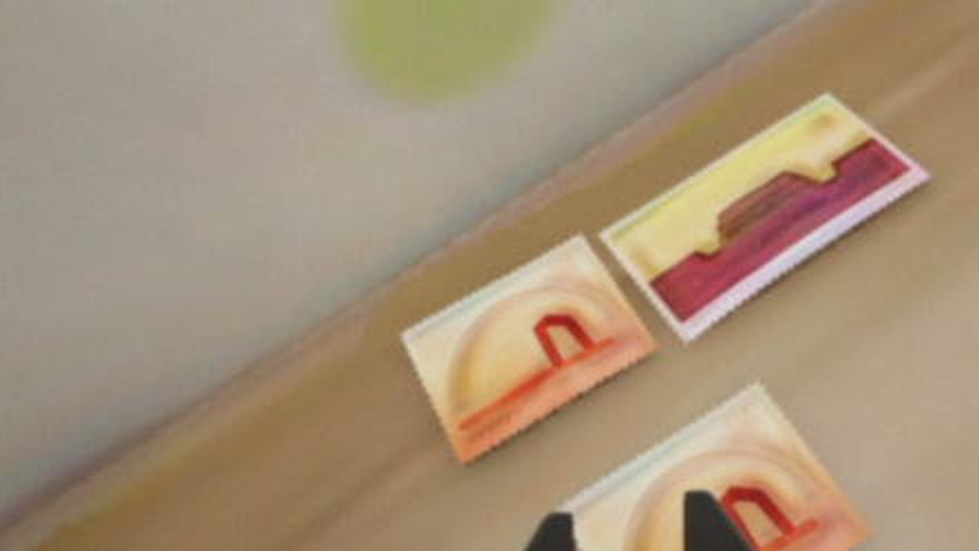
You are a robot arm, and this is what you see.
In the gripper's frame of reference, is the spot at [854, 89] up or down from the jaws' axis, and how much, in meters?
up 0.022 m
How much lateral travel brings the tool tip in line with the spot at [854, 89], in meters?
right 0.052 m
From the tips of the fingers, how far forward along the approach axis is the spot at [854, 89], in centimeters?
10.9 cm
